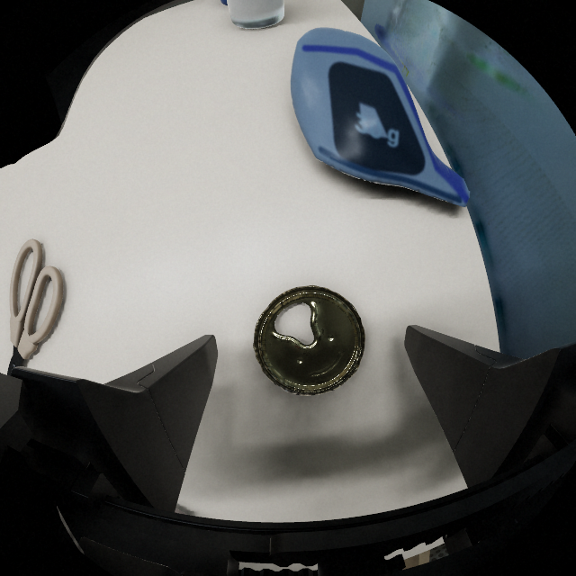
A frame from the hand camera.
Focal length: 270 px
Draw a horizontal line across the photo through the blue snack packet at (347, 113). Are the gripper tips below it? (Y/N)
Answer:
Y
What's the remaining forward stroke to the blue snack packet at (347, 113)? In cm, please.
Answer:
3.3 centimetres
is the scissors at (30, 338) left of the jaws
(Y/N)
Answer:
Y
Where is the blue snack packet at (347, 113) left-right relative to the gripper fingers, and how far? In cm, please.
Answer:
1.9 centimetres right
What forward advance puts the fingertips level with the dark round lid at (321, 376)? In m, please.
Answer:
0.006 metres
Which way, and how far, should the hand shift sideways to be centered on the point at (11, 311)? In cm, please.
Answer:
21.9 centimetres left
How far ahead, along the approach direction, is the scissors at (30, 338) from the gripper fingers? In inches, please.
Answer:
0.4 inches
